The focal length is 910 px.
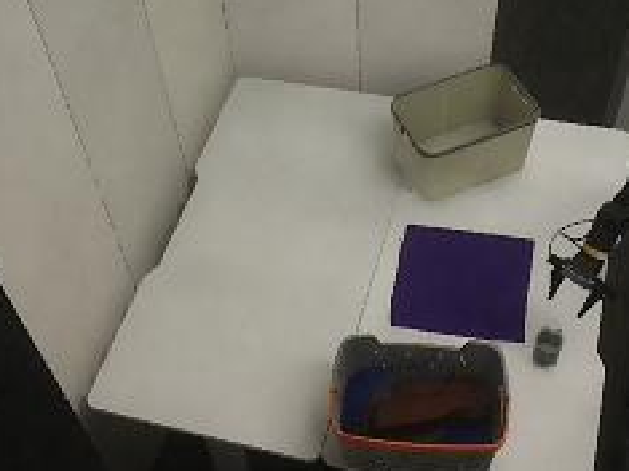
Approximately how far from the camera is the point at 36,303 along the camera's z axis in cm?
195.3

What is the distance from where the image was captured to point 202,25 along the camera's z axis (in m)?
2.591

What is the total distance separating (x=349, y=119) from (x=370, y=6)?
12.93 inches

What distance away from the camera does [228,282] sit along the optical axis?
239.7cm

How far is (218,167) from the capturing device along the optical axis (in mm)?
2661

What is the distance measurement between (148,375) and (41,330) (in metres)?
0.335

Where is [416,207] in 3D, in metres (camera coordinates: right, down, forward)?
(0.278, -0.076, 2.520)

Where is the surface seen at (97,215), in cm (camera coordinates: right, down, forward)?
(-52.2, -4.8, 217.5)

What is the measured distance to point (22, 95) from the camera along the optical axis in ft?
5.815

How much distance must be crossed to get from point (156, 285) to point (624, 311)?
5.458ft

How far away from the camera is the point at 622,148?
2.610 m

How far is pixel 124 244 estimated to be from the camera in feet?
7.721

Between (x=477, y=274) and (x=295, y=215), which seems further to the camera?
(x=295, y=215)

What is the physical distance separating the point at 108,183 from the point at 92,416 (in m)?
0.617

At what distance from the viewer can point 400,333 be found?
2268 millimetres

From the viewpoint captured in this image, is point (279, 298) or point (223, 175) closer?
point (279, 298)

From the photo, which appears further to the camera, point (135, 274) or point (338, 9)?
point (338, 9)

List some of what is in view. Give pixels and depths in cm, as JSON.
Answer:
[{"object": "purple towel", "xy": [461, 293], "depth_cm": 232.7}, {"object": "beige plastic storage box", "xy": [472, 111], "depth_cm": 265.7}, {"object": "grey perforated laundry basket", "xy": [434, 456], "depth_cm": 191.4}, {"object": "folded brown towel", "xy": [440, 408], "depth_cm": 198.0}, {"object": "blue towel", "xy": [362, 378], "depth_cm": 209.9}]
